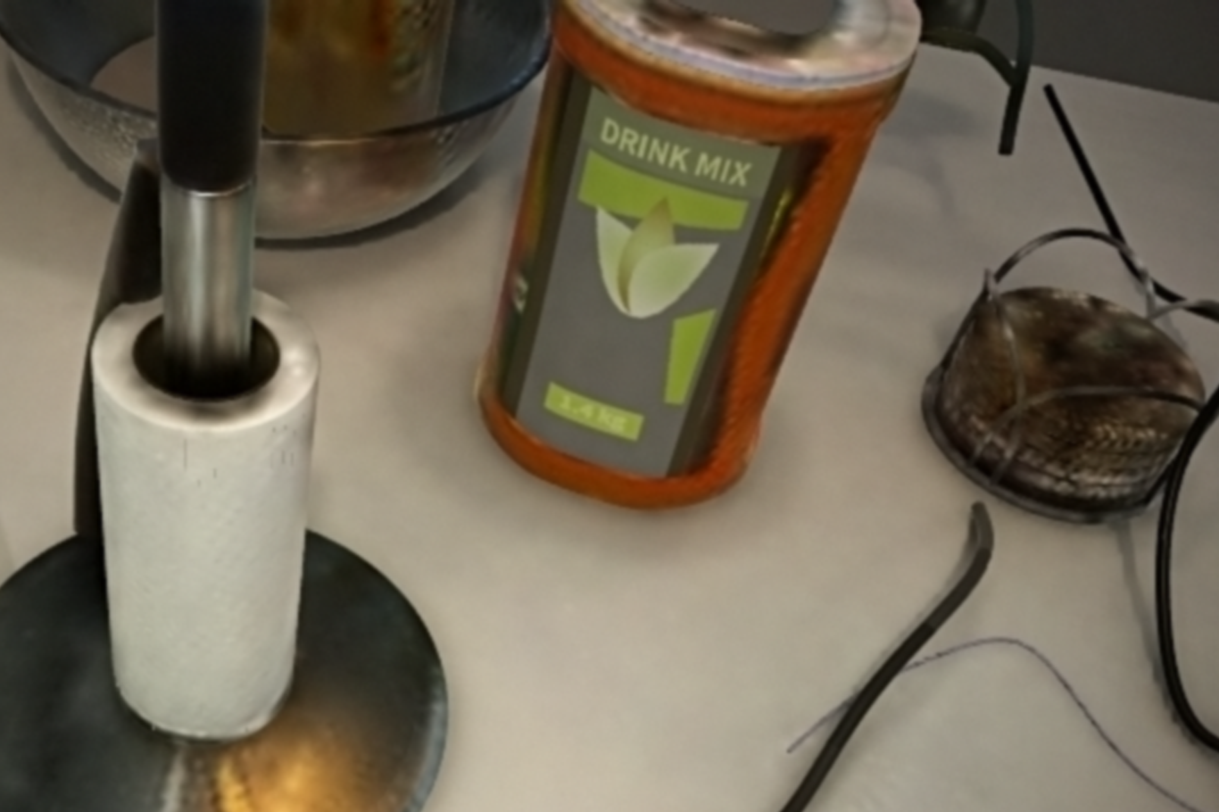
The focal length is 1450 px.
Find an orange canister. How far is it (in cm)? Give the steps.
Position in the image: (644, 171)
Opposite edges: (518, 203), (823, 265)
Size in pixels = √((823 − 518)² + (265 − 203)²) = 311 px
Real size ≈ 12.3 cm
Distance from the camera = focal length × real size ÷ size in pixels = 1450 × 12.3 ÷ 311 = 57.3 cm
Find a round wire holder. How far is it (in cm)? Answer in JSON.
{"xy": [1063, 380], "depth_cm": 66.2}
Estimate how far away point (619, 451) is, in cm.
62.6
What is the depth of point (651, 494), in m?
0.637
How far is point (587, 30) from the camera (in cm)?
51.6
